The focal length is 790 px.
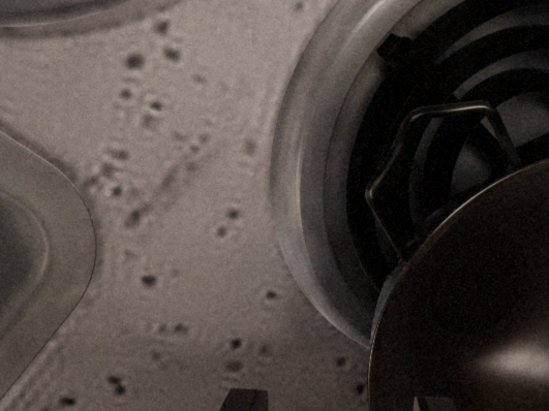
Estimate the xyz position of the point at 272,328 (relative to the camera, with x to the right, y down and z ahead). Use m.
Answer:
(-0.001, 0.036, 0.229)

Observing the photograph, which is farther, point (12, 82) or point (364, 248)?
point (364, 248)

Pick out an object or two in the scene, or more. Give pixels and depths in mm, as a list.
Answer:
- dark grey metal container [511, 338]: 231 mm

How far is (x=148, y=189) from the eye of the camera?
0.662 feet

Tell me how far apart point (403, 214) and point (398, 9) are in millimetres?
52

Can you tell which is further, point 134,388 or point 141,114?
point 134,388

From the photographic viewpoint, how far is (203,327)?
8.73 inches

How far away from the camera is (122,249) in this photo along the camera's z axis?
0.20 metres

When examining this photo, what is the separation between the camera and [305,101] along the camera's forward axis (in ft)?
0.65

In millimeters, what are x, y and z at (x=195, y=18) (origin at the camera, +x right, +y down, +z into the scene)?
(-19, -45, 190)

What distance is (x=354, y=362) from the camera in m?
0.24

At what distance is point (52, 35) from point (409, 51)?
8.4cm

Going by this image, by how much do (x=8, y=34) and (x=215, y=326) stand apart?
0.311 ft

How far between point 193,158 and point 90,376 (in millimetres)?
67

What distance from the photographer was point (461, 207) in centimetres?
17.2

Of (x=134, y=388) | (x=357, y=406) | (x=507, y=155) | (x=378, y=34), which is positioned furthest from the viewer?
(x=357, y=406)

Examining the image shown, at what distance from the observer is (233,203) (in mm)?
211

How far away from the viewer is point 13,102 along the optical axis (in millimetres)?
184
